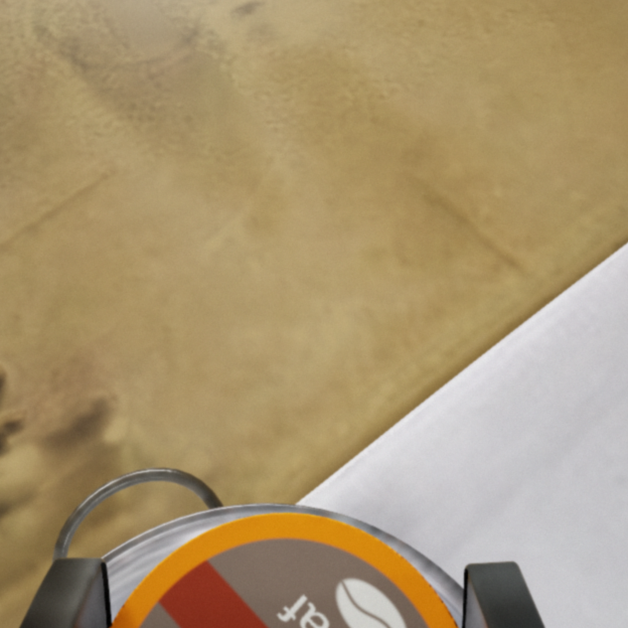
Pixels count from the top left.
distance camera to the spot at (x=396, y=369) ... 228 mm
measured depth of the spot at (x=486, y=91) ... 278 mm
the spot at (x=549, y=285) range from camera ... 242 mm
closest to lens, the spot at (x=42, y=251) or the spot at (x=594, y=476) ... the spot at (x=594, y=476)
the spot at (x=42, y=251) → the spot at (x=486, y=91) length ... 181 mm
